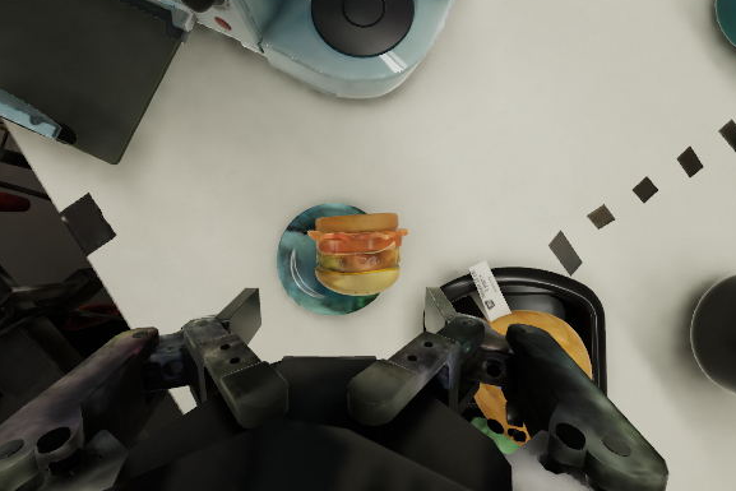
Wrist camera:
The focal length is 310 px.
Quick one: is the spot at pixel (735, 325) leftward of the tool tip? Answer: No
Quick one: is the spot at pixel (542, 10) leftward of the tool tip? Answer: No
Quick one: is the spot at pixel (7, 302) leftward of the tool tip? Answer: Yes
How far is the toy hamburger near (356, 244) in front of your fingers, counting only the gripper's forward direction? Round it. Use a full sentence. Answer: Along where the gripper points, the separation between its tips and the toy hamburger near (356, 244) is 5 centimetres.
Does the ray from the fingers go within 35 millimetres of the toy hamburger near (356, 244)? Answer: Yes
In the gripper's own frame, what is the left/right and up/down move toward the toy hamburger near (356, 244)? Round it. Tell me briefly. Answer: Move 1 centimetre right and 2 centimetres up.
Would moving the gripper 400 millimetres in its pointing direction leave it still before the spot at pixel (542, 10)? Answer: No
